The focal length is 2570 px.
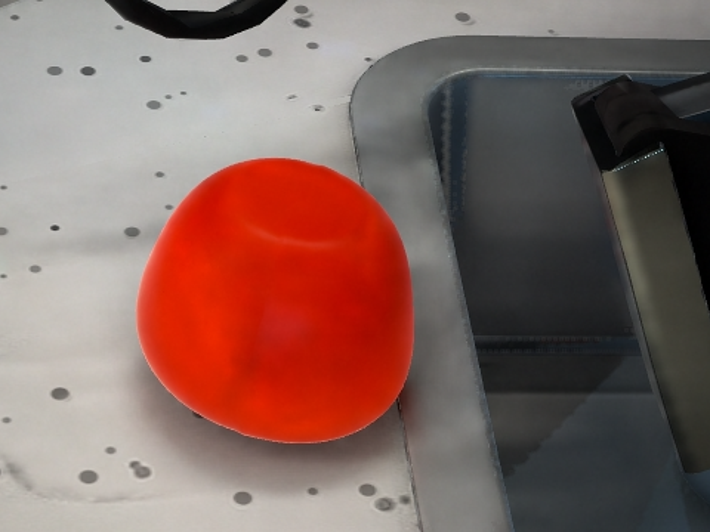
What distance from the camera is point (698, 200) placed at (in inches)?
15.76

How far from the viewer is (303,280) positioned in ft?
1.333

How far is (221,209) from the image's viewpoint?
41.2 centimetres

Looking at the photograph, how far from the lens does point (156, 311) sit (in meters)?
0.417

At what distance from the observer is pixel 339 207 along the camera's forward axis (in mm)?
417

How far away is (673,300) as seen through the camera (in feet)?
1.327

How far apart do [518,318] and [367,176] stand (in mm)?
77

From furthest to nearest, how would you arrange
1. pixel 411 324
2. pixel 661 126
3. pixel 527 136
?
1. pixel 527 136
2. pixel 411 324
3. pixel 661 126

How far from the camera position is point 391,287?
1.365ft

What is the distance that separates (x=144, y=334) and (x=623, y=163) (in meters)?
0.085

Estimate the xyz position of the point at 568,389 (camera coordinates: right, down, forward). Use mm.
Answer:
(45, 26, 542)

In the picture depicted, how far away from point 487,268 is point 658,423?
4.8cm

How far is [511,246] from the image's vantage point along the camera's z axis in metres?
0.534

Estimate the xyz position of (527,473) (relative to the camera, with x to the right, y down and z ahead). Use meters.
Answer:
(0.035, 0.042, 0.521)

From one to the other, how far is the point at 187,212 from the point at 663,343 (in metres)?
0.080

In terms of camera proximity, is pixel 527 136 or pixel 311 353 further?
pixel 527 136

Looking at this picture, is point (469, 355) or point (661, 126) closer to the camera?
point (661, 126)
